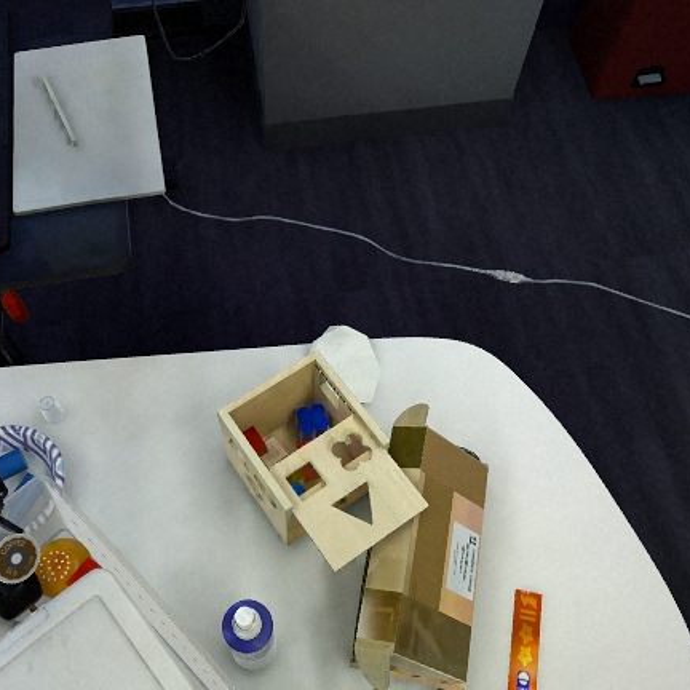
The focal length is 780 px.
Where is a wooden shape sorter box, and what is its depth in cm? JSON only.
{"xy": [348, 448], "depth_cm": 98.3}
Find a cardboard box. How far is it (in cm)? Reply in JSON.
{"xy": [400, 590], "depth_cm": 79.8}
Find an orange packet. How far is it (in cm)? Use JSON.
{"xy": [531, 622], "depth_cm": 89.9}
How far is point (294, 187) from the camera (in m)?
2.179
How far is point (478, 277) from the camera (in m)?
2.029
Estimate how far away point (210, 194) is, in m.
2.171
